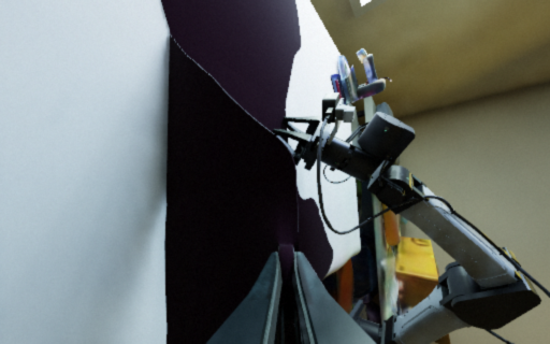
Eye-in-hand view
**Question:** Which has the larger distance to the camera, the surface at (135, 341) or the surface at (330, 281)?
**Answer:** The surface at (330, 281).

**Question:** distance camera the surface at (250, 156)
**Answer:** 0.14 m.

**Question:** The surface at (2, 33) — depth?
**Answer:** 0.14 m.

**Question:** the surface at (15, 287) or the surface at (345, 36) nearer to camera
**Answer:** The surface at (15, 287).

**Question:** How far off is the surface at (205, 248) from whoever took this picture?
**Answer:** 0.15 m.

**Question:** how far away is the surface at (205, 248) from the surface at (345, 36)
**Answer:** 1.35 m.

